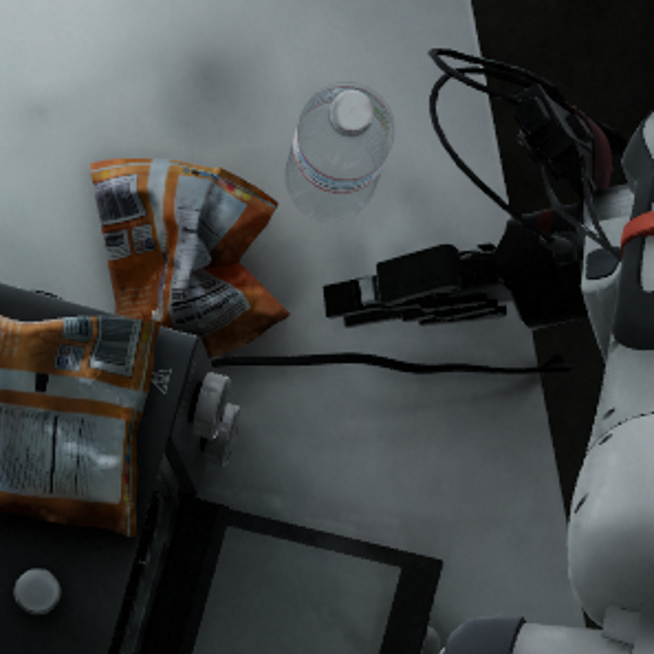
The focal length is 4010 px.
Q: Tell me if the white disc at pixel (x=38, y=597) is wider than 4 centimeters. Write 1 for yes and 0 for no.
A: 0
